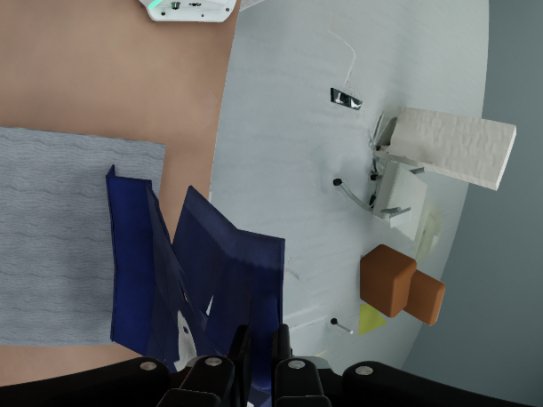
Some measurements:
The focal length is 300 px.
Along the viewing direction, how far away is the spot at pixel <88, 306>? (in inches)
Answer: Depth: 19.5 inches.
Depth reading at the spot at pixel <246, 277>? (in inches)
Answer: 5.3 inches from the camera.
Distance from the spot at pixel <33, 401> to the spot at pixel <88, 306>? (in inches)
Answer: About 22.4 inches.
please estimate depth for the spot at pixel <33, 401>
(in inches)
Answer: The depth is 1.7 inches.
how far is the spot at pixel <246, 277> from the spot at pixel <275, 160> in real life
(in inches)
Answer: Straight line: 61.3 inches.
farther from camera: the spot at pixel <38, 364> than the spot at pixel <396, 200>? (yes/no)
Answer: No.
